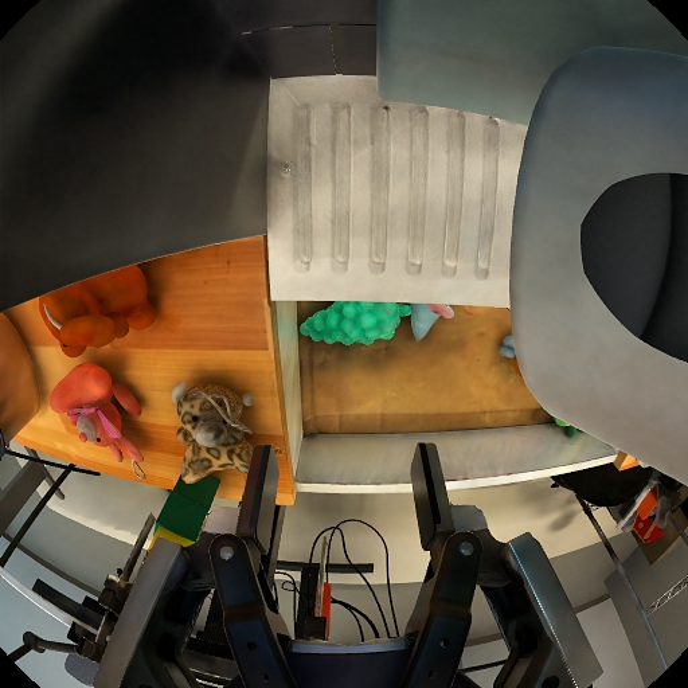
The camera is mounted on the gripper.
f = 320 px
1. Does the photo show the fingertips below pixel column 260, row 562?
No.
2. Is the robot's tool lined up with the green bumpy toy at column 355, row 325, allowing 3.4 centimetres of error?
Yes.
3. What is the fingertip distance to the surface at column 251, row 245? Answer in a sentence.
Right now, the surface at column 251, row 245 is 10.4 centimetres from the gripper tips.
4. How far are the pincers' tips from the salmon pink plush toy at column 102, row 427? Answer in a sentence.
The straight-line distance between the gripper tips and the salmon pink plush toy at column 102, row 427 is 16.5 centimetres.
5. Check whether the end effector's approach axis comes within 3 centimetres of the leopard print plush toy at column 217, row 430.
No.
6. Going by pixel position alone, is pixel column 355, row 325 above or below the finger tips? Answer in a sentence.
In the camera image, pixel column 355, row 325 is above the finger tips.
